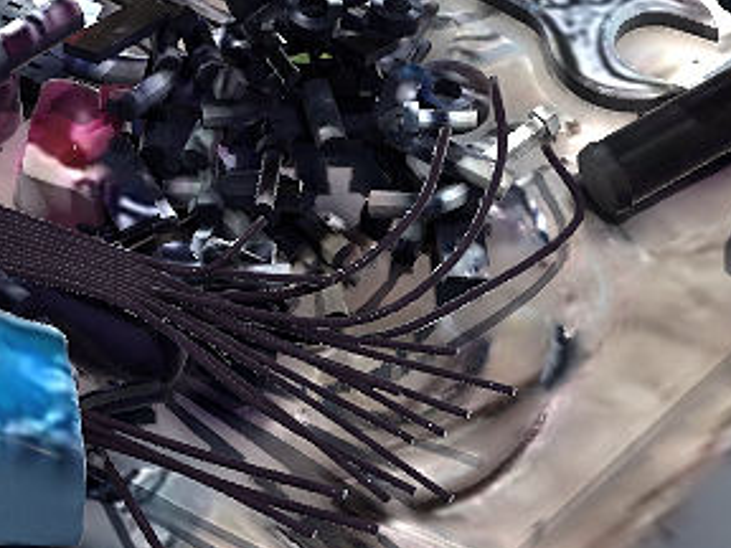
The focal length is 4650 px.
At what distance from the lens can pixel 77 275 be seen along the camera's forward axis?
6.235ft

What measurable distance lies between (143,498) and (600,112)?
28.8 centimetres

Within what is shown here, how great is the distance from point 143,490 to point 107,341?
0.207 ft

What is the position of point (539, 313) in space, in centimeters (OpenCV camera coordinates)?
(7.3, 1.7, 195.1)

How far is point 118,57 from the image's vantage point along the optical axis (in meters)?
2.00

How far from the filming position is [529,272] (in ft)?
6.45

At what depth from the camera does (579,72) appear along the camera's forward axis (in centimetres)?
202.4

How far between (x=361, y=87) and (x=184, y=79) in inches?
2.99

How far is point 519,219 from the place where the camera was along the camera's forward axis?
6.513ft

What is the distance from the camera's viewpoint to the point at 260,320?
188.0 cm

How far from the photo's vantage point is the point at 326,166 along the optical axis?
200.3cm

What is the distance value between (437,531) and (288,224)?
159 mm

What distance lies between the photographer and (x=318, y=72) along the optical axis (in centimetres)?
197.6

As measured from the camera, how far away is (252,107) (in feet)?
6.35

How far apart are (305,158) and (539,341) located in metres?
0.14

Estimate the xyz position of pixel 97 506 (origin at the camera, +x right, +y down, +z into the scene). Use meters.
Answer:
(-0.108, 0.094, 1.882)

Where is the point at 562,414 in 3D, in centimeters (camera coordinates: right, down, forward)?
(8.1, 5.8, 191.6)
